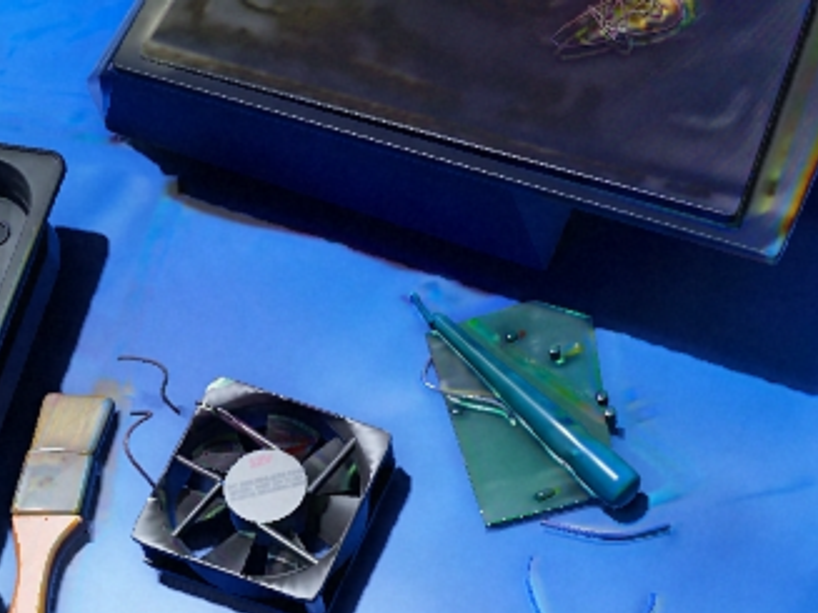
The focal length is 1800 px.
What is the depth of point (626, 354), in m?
0.764
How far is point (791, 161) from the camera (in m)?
0.717
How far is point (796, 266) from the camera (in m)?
0.784
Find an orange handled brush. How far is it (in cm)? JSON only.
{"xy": [51, 456], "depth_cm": 73.0}
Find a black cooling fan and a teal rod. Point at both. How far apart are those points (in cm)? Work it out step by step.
Black cooling fan: at (293, 574), depth ≈ 69.0 cm
Teal rod: at (536, 409), depth ≈ 73.3 cm
Gap in the image plane ≈ 11.4 cm
Depth gap = 73.3 - 69.0 = 4.3 cm
Straight-line distance = √(gap in the image plane² + depth gap²) = √(11.4² + 4.3²) = 12.2 cm
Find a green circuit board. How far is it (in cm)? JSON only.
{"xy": [484, 421], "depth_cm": 74.5}
